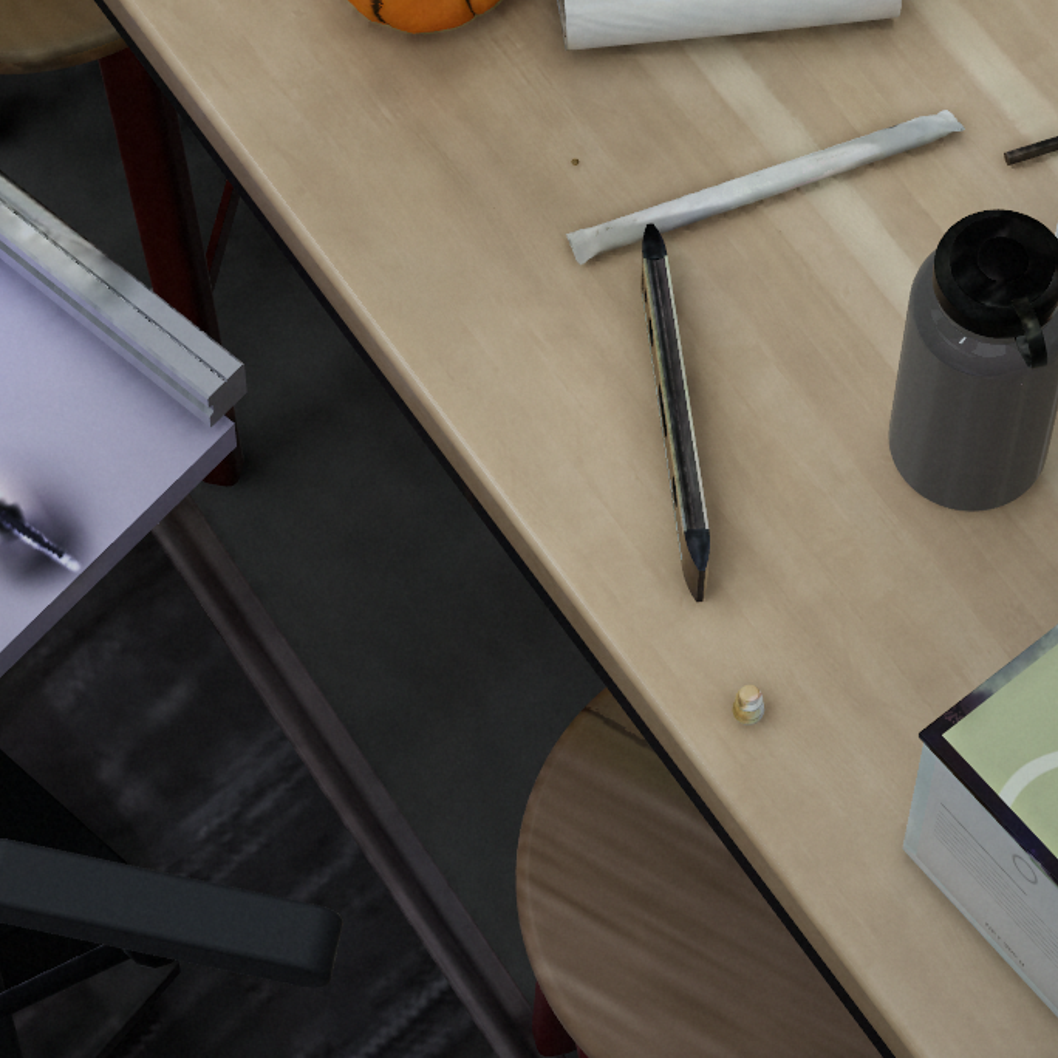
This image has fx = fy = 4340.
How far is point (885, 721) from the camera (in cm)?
240.8
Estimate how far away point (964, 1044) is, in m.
2.315
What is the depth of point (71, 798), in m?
3.422
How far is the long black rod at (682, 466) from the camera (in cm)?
262.0
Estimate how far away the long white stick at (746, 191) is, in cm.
261.9
